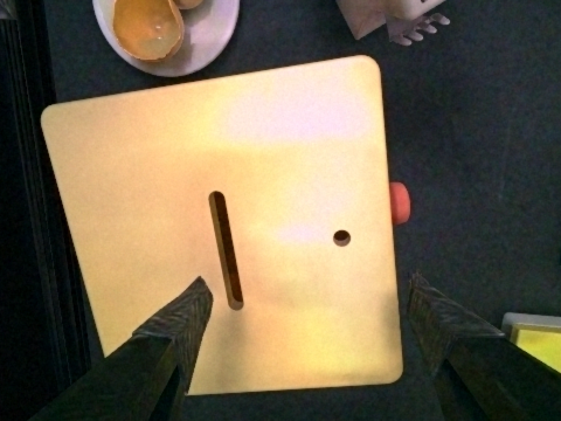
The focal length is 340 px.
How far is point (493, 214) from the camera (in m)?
0.252
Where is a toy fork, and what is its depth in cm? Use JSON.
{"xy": [395, 26], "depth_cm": 16.1}
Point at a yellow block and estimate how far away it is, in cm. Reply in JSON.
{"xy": [528, 319], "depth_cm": 25.4}
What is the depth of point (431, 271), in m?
0.266
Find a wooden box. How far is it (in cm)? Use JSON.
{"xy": [309, 255], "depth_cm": 15.5}
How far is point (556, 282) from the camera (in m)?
0.259
